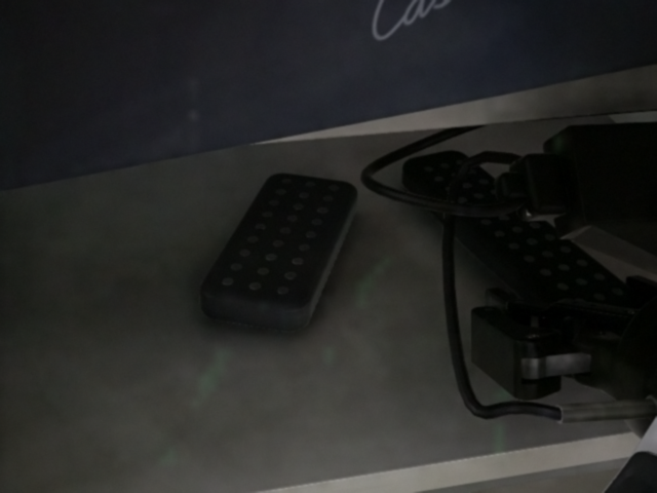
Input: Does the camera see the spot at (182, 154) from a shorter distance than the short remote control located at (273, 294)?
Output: Yes.
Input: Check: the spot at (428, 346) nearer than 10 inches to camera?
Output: No.
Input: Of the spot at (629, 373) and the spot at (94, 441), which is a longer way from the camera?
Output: The spot at (94, 441) is farther.
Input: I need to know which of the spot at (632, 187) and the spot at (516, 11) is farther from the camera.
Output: The spot at (632, 187) is more distant.
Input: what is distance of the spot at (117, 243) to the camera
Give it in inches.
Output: The camera is 21.0 inches from the spot at (117, 243).
